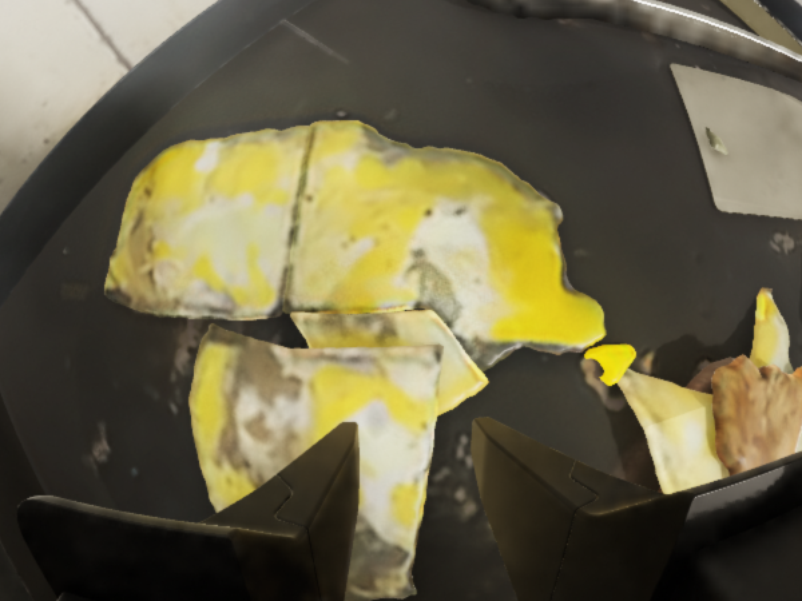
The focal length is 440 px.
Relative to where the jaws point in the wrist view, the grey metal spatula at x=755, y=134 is 5 inches up.
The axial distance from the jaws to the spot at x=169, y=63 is 5 inches.
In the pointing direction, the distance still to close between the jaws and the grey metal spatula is 4 inches.
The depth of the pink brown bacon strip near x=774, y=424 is 6 inches.
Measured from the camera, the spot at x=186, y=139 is 9 inches away.
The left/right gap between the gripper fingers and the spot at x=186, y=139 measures 5 inches to the left.
